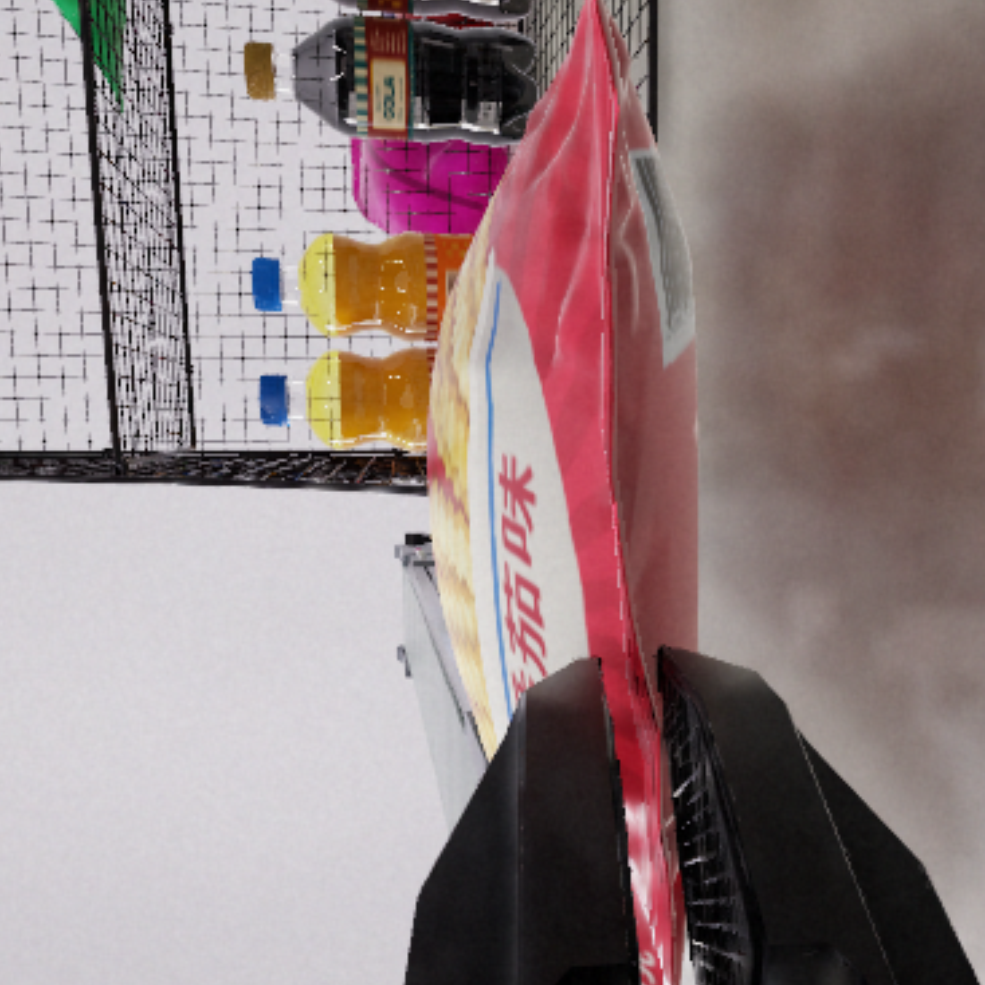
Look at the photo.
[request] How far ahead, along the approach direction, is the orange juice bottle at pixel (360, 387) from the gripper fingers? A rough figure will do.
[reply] 41 centimeters
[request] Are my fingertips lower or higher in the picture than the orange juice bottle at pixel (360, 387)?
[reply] lower
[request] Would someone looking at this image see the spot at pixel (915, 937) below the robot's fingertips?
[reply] yes
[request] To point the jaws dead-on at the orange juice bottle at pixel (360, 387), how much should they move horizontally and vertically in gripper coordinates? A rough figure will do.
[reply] left 11 centimeters; down 8 centimeters
